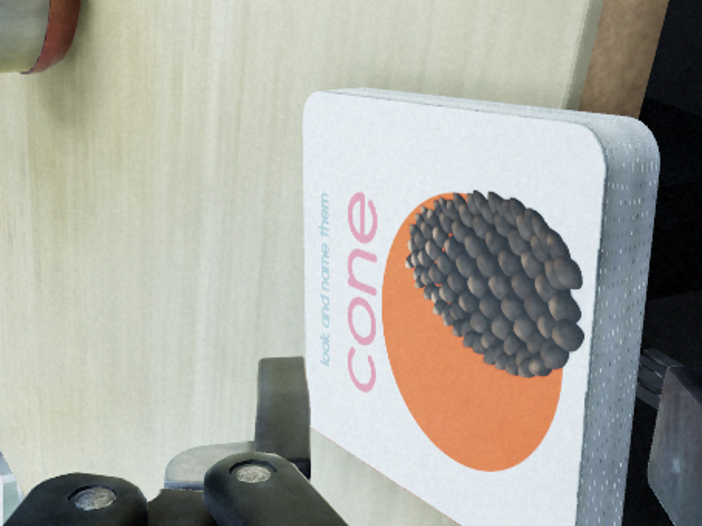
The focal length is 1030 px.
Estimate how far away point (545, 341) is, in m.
0.191
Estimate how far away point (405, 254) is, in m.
0.225
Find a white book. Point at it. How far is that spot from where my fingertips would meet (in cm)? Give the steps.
Where the fingertips would meet: at (474, 402), depth ≈ 17.2 cm
White book: at (453, 220), depth ≈ 20.8 cm
Ahead = object depth - fingertip depth = 20.8 - 17.2 = 3.6 cm
Right of the fingertips ≈ 0.3 cm
Down from the fingertips ≈ -3.6 cm
Total distance = √(ahead² + right² + down²) = √(3.6² + 0.3² + (-3.6)²) = 5.1 cm
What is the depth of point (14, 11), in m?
0.399
